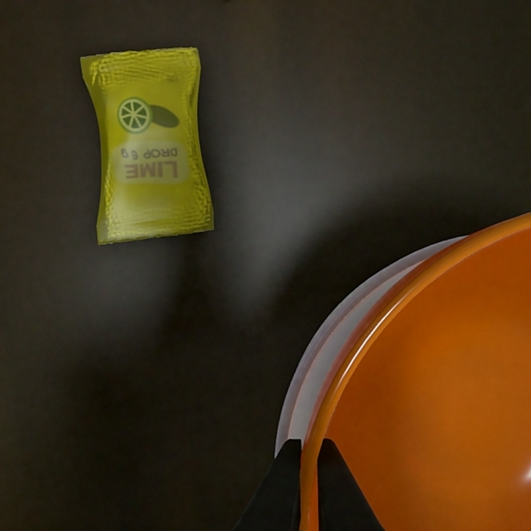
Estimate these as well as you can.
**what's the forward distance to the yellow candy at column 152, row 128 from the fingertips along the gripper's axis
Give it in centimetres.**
8.2 cm

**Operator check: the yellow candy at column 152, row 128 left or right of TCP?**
Left

